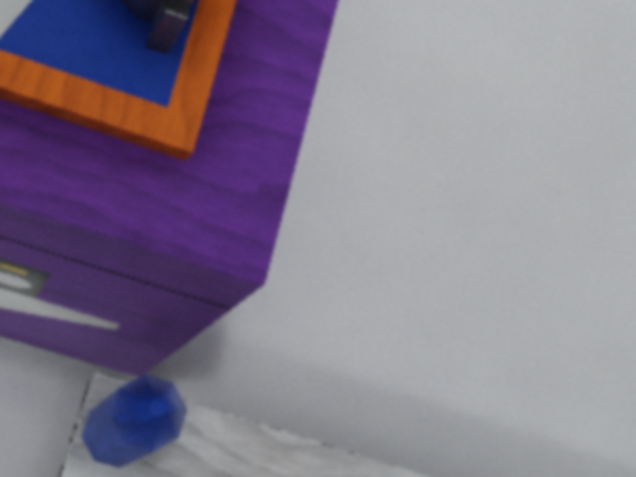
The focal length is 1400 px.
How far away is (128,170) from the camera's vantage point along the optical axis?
226 mm

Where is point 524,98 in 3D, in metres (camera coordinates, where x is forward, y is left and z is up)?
(0.381, -0.056, 0.038)

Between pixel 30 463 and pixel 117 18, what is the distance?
13.1cm

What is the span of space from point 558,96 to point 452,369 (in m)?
0.084

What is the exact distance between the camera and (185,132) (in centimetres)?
22.5

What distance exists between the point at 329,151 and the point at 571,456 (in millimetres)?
100

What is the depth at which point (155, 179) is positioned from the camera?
22.7 cm

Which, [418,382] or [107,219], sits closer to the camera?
[107,219]

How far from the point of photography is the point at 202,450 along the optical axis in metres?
0.288

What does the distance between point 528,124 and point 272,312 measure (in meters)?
0.091

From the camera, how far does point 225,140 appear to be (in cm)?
23.3

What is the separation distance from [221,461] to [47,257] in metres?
0.067

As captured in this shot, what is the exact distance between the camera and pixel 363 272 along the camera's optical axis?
1.164ft

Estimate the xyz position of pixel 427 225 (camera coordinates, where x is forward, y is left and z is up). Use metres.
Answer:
(0.363, -0.028, 0.003)

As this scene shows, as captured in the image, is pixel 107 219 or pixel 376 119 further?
pixel 376 119

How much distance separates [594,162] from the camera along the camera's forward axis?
1.258 ft

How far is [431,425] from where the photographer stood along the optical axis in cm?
35.1

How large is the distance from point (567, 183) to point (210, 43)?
0.172 metres

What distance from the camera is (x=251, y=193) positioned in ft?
0.760

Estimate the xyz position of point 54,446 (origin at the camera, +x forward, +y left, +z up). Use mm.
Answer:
(321, 61, -48)
